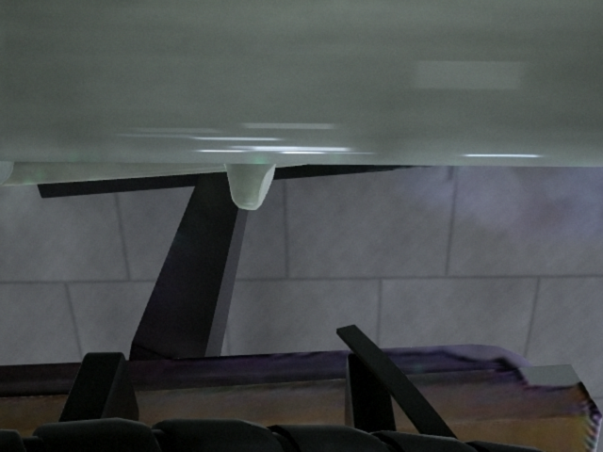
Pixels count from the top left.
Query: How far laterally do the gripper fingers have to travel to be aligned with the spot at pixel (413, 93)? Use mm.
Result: right: 31mm
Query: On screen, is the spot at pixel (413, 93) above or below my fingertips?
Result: above
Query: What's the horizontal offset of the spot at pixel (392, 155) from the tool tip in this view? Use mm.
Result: right: 28mm
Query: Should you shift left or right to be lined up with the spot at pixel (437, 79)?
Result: right
